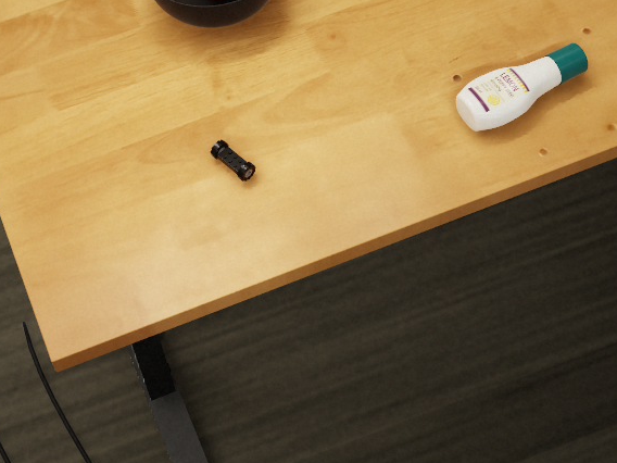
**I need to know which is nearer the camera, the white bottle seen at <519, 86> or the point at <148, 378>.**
the white bottle seen at <519, 86>

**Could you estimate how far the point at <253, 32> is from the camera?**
162 cm

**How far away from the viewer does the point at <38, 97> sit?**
159 cm

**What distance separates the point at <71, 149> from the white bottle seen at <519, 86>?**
49 cm

